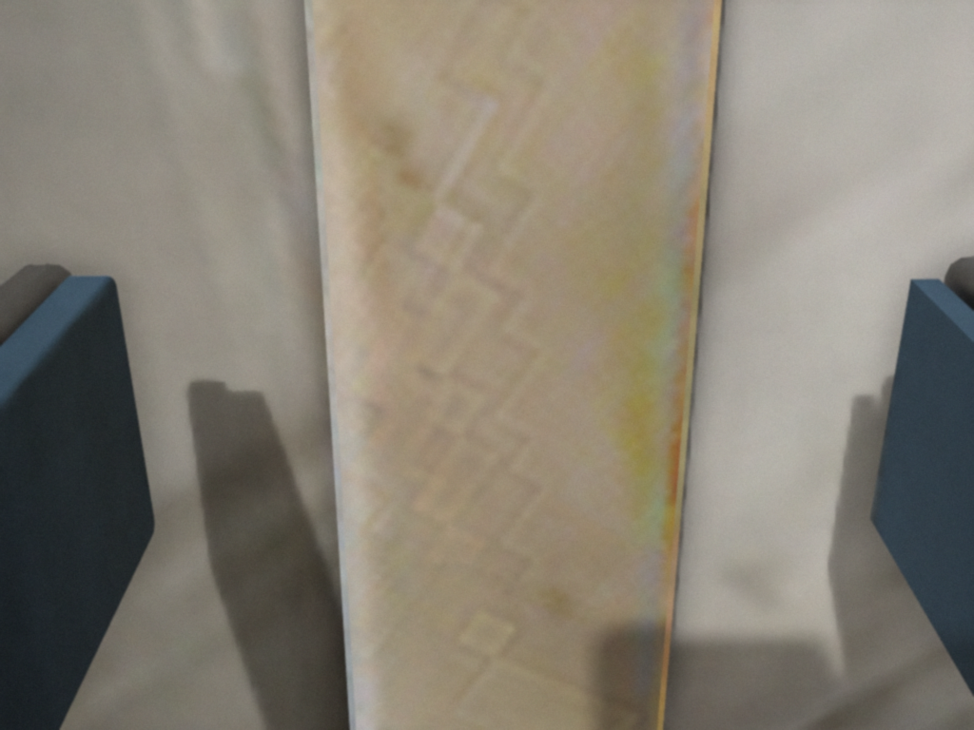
Input: Current distance from fingertips to the point at (952, 707)?
[1] 4 cm
[2] 2 cm
[3] 7 cm
[4] 1 cm
Output: [3] 7 cm
Input: Is the point at (748, 122) within 1.2 cm of the gripper's line of approach?
[1] Yes
[2] No
Output: [2] No
Input: how much further forward from the gripper tips to the point at (748, 122)
[centimetres] Roughly is fine.
Output: 2 cm
Input: Tell me how to nudge the arm so it's aiming right at the point at (150, 231).
[1] left: 3 cm; up: 1 cm
[2] right: 3 cm; up: 1 cm
Output: [1] left: 3 cm; up: 1 cm
Input: How far in front of the tool tip does the point at (150, 231) sit along the gripper's pointing direction, ignoring sideways offset?
[1] 9 cm
[2] 19 cm
[3] 2 cm
[4] 4 cm
Output: [3] 2 cm
